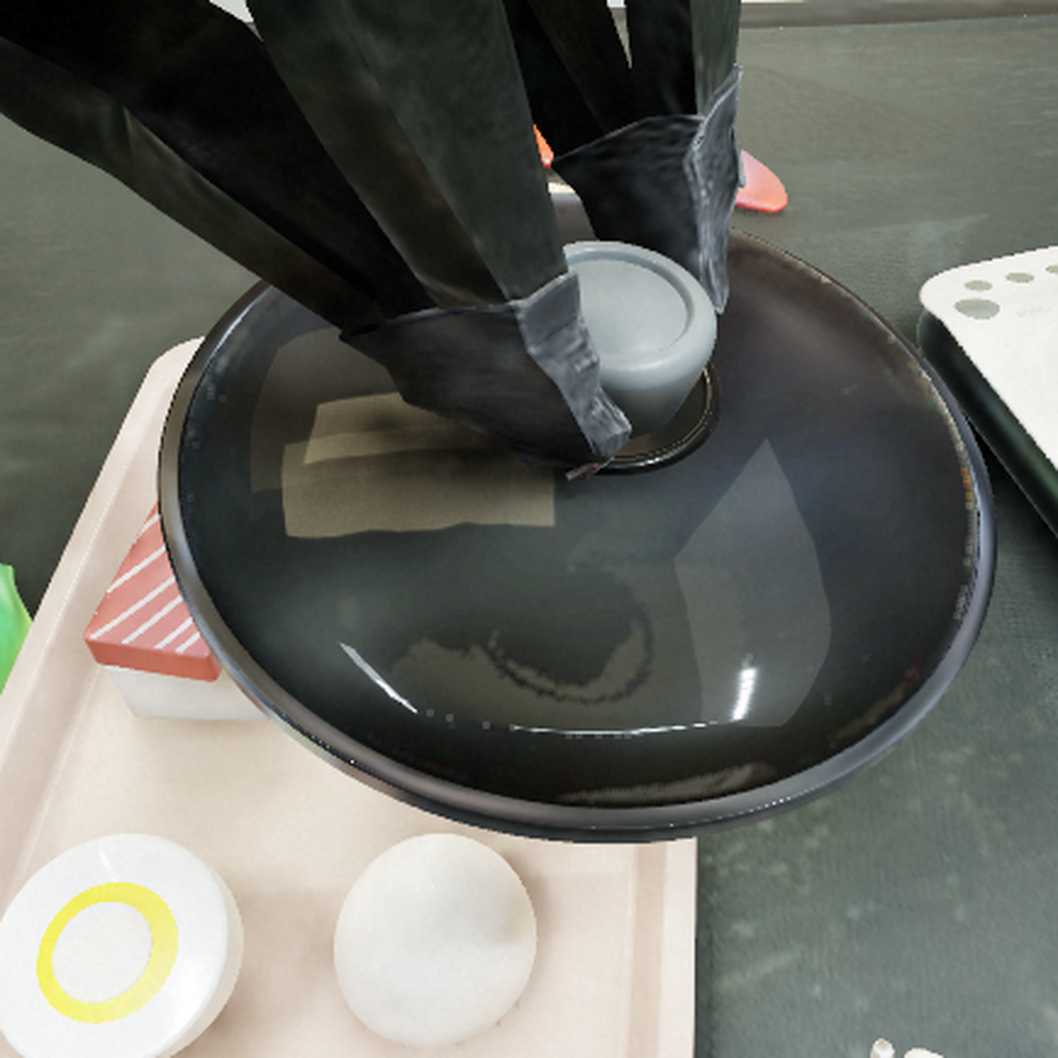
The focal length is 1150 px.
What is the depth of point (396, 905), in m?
0.206
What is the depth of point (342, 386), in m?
0.152
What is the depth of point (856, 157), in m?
0.434
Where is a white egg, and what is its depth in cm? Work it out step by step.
Location: (132, 995)
Endpoints: (32, 877), (194, 1040)
Apparent size = √((194 - 32)² + (1040 - 877)²) = 230 px
Physical size ≈ 4.1 cm
Distance = focal length × physical size / apparent size = 1150 × 4.1 / 230 = 20.5 cm
